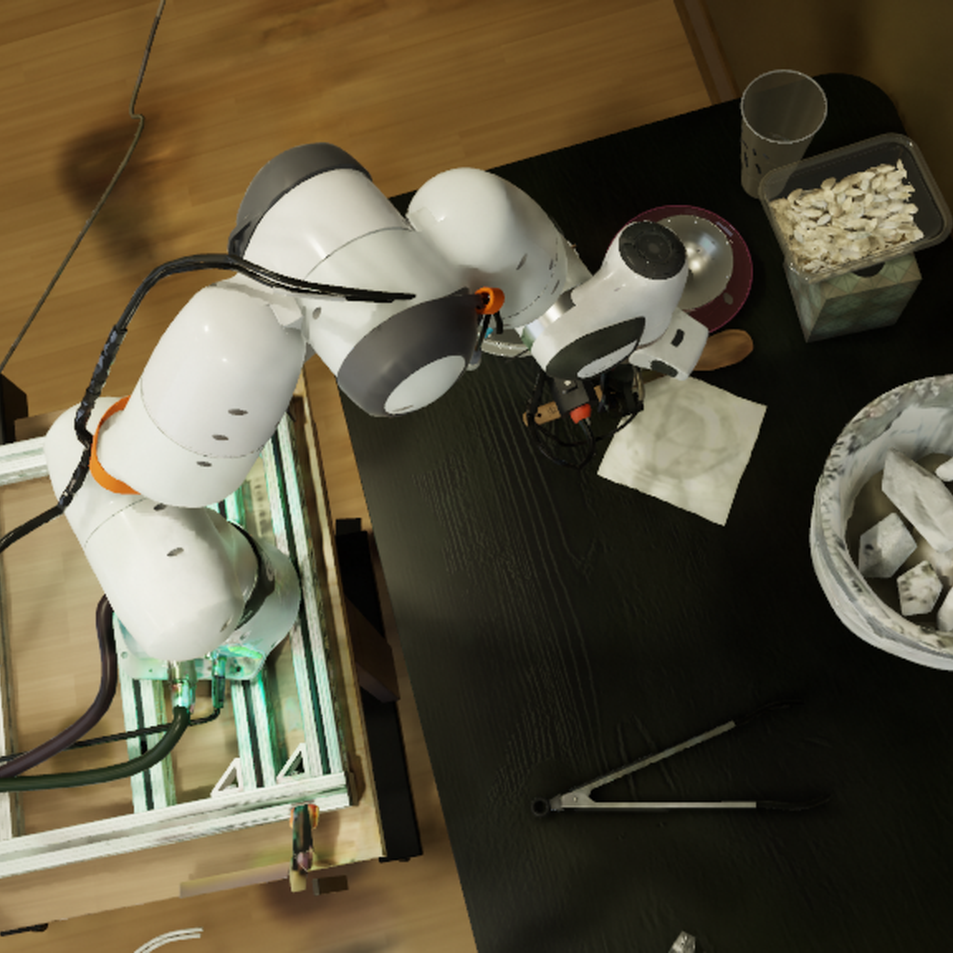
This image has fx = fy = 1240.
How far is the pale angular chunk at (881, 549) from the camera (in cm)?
121.4
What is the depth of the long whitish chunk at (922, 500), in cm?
129.1
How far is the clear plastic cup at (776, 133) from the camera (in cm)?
149.8
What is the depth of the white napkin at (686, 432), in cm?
158.7
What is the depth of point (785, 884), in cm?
137.3
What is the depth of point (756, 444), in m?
1.520
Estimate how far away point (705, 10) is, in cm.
238.7
